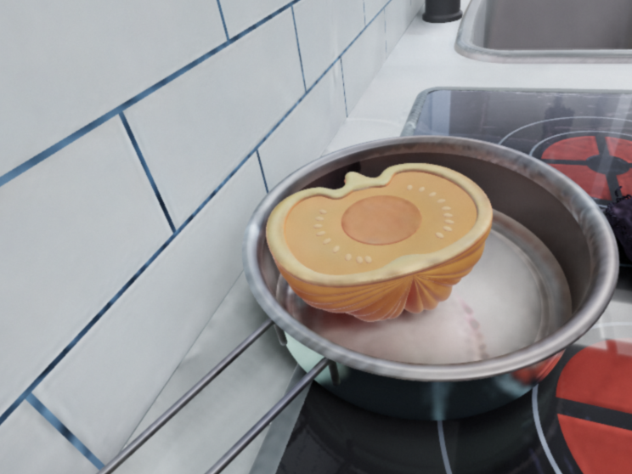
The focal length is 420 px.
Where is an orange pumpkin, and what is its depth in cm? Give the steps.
Pixel: (392, 245)
Endpoints: (274, 260), (491, 226)
Apparent span = sqrt((491 - 274)^2 + (260 - 226)^2) = 220 px
True span ≈ 5.5 cm
Distance from the camera = focal length * true span / apparent span = 420 * 5.5 / 220 = 10.5 cm
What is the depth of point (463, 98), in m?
0.244
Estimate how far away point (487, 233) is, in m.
0.107
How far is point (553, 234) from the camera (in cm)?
13.1
